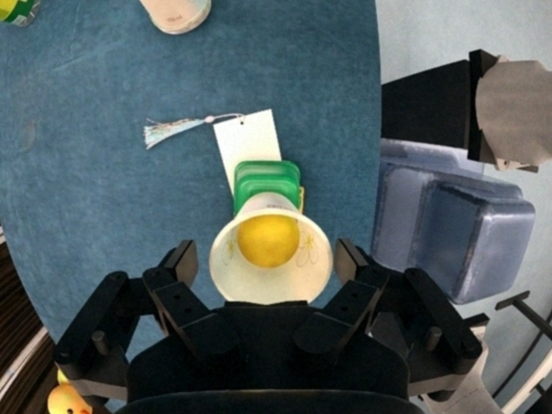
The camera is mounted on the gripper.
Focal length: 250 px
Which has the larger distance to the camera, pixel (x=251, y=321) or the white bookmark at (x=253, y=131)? It would be the white bookmark at (x=253, y=131).
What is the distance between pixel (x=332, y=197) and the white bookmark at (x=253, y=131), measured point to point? Looks like 0.123 metres.
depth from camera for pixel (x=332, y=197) The camera is 0.304 metres from pixel (x=332, y=197).
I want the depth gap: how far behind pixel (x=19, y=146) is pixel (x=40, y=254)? Pixel (x=40, y=254) sits 0.058 metres further back.
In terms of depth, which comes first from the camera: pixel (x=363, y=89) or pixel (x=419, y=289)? Going with pixel (x=419, y=289).
